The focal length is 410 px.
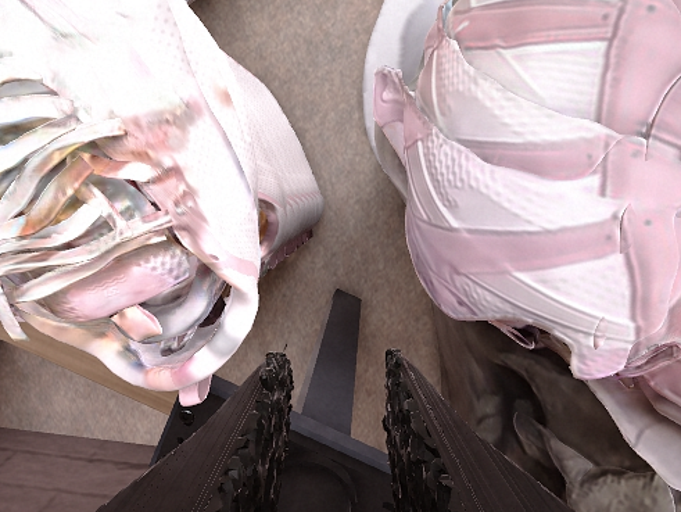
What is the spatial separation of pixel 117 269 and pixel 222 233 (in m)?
0.045

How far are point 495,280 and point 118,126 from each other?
157 mm

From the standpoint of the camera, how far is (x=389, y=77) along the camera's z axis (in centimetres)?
24.1

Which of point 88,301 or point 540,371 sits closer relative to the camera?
point 88,301

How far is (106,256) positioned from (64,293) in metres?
0.039

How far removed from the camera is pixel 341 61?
1.834ft

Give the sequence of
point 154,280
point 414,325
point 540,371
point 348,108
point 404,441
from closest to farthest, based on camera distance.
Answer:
point 404,441
point 154,280
point 540,371
point 348,108
point 414,325

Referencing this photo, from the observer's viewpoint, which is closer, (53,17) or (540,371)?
(53,17)

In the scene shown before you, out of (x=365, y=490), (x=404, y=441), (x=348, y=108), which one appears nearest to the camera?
(x=404, y=441)

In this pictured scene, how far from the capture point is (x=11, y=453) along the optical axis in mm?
685

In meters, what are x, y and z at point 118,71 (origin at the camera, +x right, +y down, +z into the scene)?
(-0.089, -0.074, 0.165)

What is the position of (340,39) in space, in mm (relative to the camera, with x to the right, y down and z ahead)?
(0, -293, 553)

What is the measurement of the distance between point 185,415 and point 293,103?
17.61 inches

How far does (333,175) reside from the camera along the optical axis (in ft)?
1.950

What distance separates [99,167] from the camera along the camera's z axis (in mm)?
144

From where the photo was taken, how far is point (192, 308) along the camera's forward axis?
20.1cm

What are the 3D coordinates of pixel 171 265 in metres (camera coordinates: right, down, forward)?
(-0.072, 0.004, 0.173)

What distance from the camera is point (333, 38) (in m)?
0.553

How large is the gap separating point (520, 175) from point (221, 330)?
15.2 cm

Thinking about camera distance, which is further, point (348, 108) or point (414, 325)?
point (414, 325)

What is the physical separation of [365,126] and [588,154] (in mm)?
457

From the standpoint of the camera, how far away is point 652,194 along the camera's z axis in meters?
0.149

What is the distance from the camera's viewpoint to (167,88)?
0.182 meters
